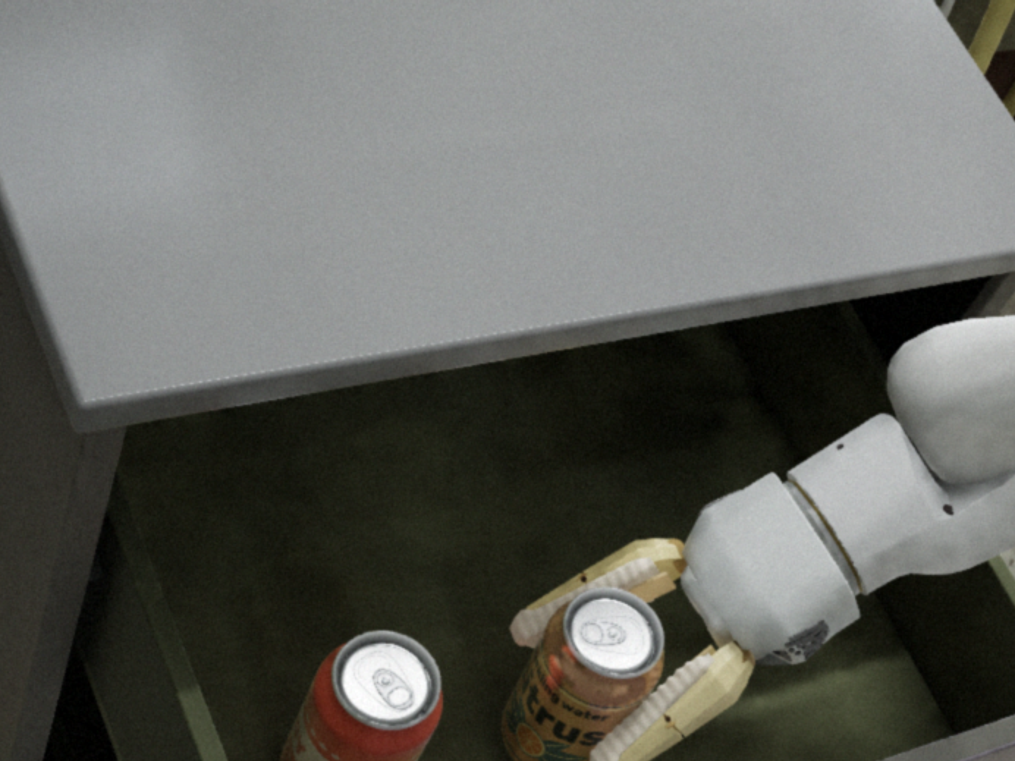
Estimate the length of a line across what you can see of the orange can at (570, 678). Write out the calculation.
Actual span ≈ 6.2 cm
Edges: (529, 658), (633, 711)
Span in pixels = √((633 − 529)² + (711 − 658)²) = 117 px
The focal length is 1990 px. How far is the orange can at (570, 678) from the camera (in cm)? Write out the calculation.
Depth = focal length × actual span / span in pixels = 1990 × 6.2 / 117 = 105.5 cm
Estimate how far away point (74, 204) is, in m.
0.883
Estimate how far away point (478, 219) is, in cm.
97.0
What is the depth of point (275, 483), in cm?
115.9
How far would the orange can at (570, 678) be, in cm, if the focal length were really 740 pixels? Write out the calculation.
Depth = focal length × actual span / span in pixels = 740 × 6.2 / 117 = 39.2 cm
